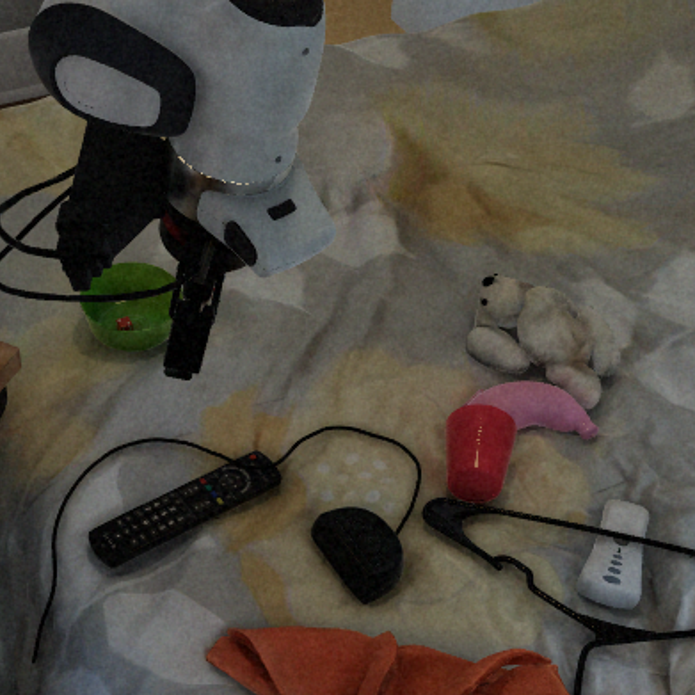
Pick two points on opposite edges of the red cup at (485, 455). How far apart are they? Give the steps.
Physical span ≈ 6.7 cm
Edge pixels: (446, 447), (509, 460)
Span in pixels = √((509 − 446)² + (460 − 447)²) = 64 px
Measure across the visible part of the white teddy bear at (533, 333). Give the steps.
Physical span ≈ 17.6 cm
Edge pixels: (479, 309), (614, 369)
Span in pixels = √((614 − 479)² + (369 − 309)²) = 148 px
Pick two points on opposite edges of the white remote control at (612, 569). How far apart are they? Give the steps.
Physical span ≈ 7.1 cm
Edge pixels: (605, 604), (620, 538)
Span in pixels = √((620 − 605)² + (604 − 538)²) = 68 px
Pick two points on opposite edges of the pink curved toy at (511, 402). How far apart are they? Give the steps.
Physical span ≈ 13.2 cm
Edge pixels: (471, 397), (586, 413)
Span in pixels = √((586 − 471)² + (413 − 397)²) = 116 px
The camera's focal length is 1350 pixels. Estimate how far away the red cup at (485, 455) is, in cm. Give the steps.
Depth = focal length × physical span ÷ span in pixels = 1350 × 6.7 ÷ 64 = 141.3 cm
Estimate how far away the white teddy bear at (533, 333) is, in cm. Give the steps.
Depth = focal length × physical span ÷ span in pixels = 1350 × 17.6 ÷ 148 = 160.5 cm
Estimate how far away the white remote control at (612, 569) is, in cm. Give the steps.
Depth = focal length × physical span ÷ span in pixels = 1350 × 7.1 ÷ 68 = 141.0 cm
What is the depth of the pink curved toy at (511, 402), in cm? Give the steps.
Depth = focal length × physical span ÷ span in pixels = 1350 × 13.2 ÷ 116 = 153.6 cm
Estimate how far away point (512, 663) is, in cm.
121.2
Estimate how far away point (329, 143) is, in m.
1.876
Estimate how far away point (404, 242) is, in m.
1.696
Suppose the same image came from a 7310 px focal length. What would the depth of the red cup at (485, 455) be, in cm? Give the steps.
Depth = focal length × physical span ÷ span in pixels = 7310 × 6.7 ÷ 64 = 765.3 cm
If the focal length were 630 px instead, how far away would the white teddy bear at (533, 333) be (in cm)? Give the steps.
Depth = focal length × physical span ÷ span in pixels = 630 × 17.6 ÷ 148 = 74.9 cm
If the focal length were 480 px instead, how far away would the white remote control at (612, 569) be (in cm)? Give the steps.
Depth = focal length × physical span ÷ span in pixels = 480 × 7.1 ÷ 68 = 50.1 cm
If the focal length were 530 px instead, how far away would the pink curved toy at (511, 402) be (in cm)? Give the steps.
Depth = focal length × physical span ÷ span in pixels = 530 × 13.2 ÷ 116 = 60.3 cm
